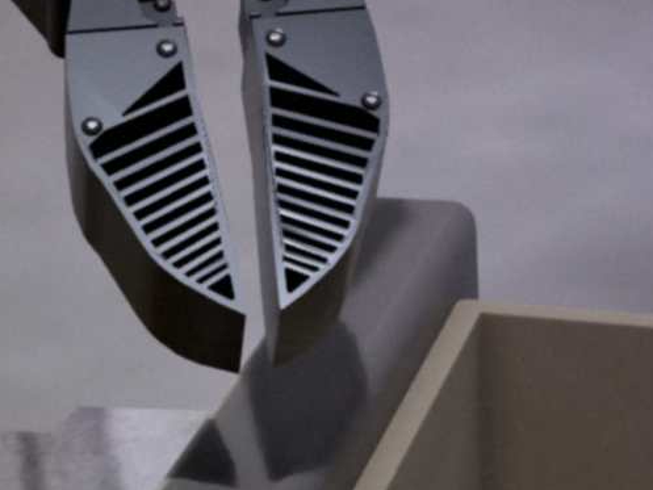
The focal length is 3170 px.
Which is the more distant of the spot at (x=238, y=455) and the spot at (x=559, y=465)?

the spot at (x=559, y=465)

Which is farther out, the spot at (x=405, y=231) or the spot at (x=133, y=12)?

the spot at (x=405, y=231)

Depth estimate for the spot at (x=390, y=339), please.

641 millimeters

